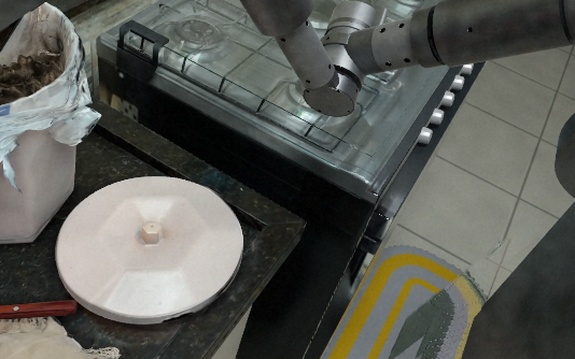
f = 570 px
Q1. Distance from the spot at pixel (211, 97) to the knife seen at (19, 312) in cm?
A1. roughly 47.8 centimeters

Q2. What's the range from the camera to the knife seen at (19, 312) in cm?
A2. roughly 61.3 centimeters

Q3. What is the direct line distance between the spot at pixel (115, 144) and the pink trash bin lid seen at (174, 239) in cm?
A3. roughly 21.0 centimeters

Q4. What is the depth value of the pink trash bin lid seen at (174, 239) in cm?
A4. roughly 69.5 centimeters

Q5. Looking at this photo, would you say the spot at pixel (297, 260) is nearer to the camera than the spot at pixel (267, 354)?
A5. yes

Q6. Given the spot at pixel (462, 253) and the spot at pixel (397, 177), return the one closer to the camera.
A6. the spot at pixel (397, 177)

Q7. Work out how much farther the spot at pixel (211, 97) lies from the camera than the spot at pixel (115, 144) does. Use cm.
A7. roughly 14.1 centimeters

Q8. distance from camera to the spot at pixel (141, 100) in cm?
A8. roughly 105.3 centimeters

